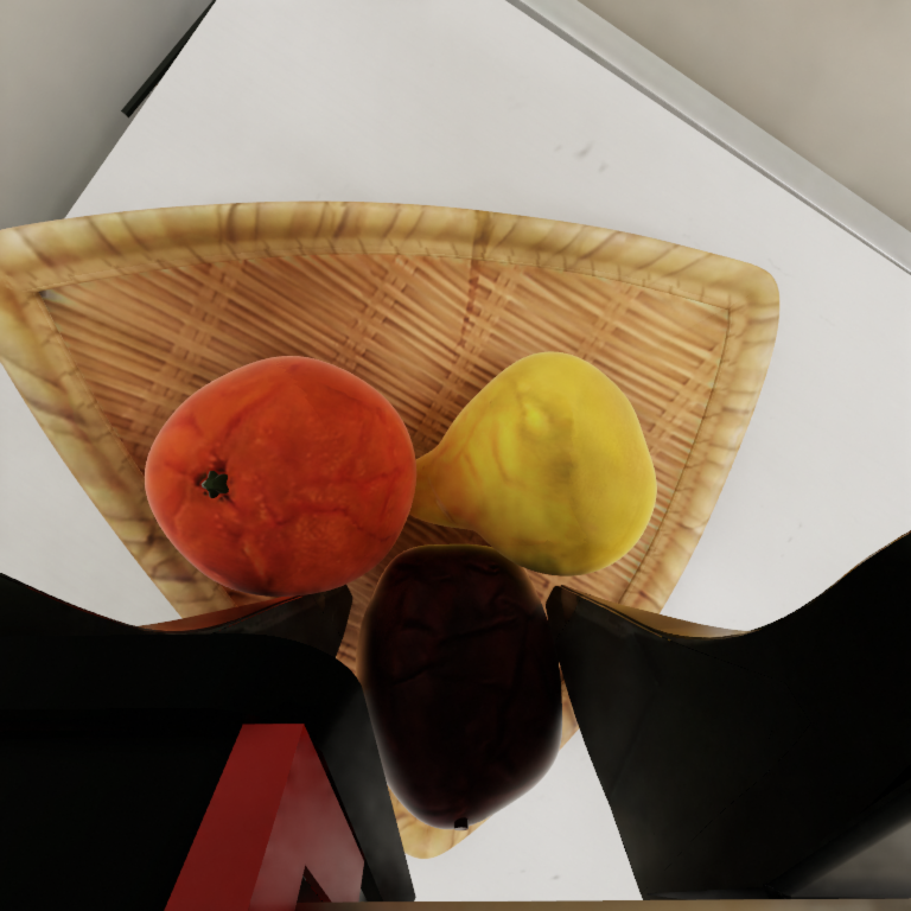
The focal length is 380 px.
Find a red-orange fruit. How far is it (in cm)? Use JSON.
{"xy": [235, 472], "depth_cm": 7.8}
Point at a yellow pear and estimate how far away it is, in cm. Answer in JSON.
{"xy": [572, 483], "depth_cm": 9.1}
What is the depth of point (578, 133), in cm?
17.4
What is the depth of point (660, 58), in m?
0.181
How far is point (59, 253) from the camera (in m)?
0.095
